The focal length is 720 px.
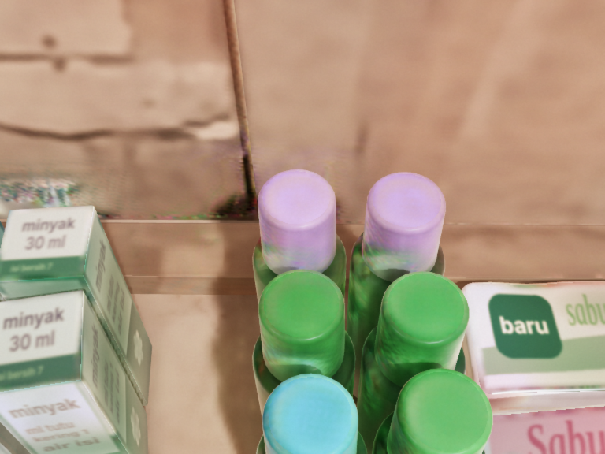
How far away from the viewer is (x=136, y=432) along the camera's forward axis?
26.6 centimetres

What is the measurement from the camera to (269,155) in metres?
0.31

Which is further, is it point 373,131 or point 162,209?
point 162,209

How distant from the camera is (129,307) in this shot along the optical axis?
274mm

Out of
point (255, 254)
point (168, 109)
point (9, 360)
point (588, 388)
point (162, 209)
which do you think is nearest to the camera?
point (9, 360)

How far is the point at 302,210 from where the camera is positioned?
0.21m

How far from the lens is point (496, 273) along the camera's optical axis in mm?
313

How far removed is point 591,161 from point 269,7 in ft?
0.49

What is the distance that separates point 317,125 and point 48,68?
0.11 m

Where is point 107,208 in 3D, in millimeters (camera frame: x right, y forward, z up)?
(-100, 369, 10)

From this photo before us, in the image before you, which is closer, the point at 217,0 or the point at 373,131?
the point at 217,0

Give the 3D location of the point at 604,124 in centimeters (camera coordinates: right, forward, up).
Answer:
(11.8, 28.1, 4.0)

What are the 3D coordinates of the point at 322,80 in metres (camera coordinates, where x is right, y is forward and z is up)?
(0.008, 0.272, 0.055)

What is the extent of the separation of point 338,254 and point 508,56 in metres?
0.10

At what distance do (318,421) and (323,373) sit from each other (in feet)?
0.10

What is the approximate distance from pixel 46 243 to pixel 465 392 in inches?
5.29

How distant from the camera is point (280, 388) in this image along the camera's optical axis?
0.571ft

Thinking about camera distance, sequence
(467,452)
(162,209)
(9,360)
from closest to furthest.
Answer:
(467,452)
(9,360)
(162,209)

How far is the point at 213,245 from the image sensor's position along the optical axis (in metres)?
0.33

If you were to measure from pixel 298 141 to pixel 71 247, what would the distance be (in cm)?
11.2

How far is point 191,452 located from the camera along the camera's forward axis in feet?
0.93

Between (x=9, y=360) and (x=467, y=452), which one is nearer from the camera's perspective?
(x=467, y=452)

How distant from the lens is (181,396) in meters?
0.30
